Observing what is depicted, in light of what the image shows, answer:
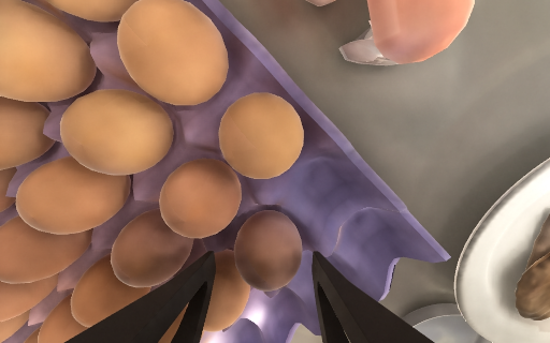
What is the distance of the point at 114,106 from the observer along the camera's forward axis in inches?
3.49

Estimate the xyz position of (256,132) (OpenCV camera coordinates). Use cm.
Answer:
(-0.7, -1.5, 8.2)

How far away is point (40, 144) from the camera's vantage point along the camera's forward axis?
0.115 meters

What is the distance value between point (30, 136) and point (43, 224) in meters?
0.047

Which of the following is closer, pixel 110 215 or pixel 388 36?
pixel 388 36

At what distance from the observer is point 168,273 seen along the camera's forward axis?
0.388 feet

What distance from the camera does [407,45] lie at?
8.7cm

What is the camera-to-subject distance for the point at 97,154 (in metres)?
0.087

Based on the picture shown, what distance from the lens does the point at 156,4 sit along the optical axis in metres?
0.072

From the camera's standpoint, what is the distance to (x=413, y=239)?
139 mm

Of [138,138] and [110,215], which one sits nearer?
[138,138]

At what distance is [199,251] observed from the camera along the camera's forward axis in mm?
151

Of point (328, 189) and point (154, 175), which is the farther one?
point (328, 189)

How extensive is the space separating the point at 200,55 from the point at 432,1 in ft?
0.284

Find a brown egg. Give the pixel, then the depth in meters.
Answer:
(272, 238), 0.113 meters

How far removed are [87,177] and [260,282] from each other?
10.3 centimetres

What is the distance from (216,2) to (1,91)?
0.097 metres

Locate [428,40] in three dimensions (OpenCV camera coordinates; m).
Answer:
(0.060, -0.052, 0.083)
